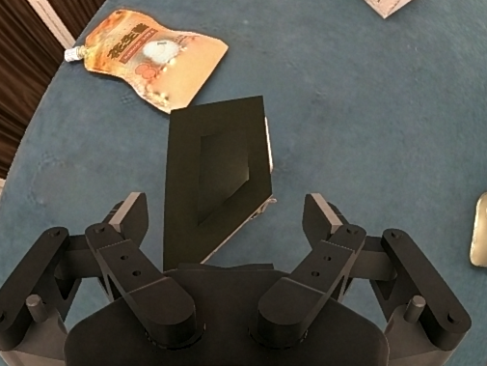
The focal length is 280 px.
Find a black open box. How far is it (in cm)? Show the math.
Position in the image: (216, 186)
Opposite edges: (164, 189), (270, 177)
Apparent span = √((270 − 164)² + (189 − 177)²) = 107 px
Physical span ≈ 6.7 cm
Distance from the camera = focal length × physical span / apparent span = 280 × 6.7 / 107 = 17.5 cm
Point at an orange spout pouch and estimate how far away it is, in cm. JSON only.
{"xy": [183, 66], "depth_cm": 28.5}
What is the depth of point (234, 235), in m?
0.265
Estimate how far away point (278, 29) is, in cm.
32.8
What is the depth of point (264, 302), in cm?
5.9
